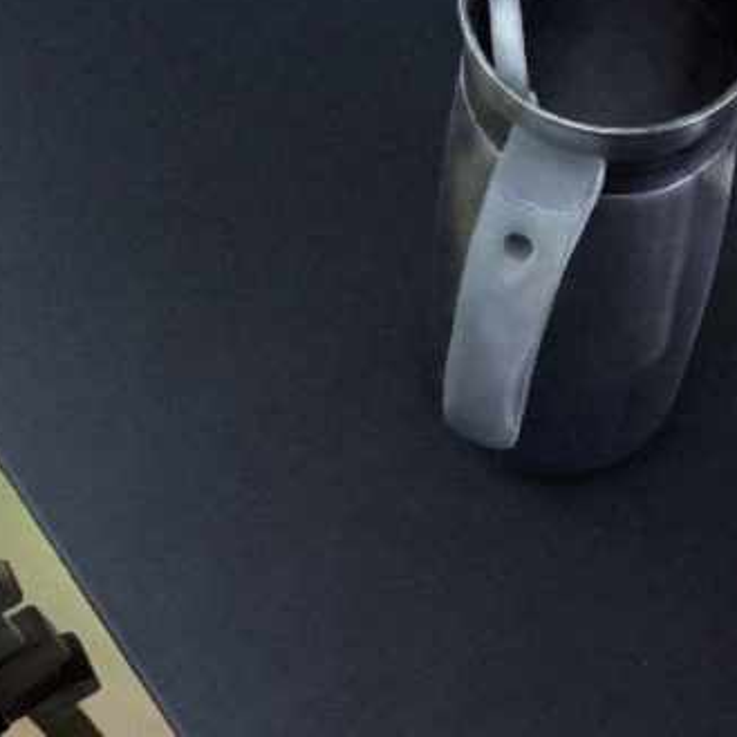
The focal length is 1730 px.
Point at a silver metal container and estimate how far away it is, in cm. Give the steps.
Pixel: (558, 301)
Edge pixels: (445, 140), (727, 208)
Span in the image = sqrt((727 - 445)^2 + (208 - 140)^2) = 290 px
Actual span ≈ 8.5 cm
Depth = focal length * actual span / span in the image = 1730 * 8.5 / 290 = 50.7 cm
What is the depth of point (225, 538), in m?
0.617
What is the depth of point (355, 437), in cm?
63.6
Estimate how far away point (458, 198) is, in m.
0.511
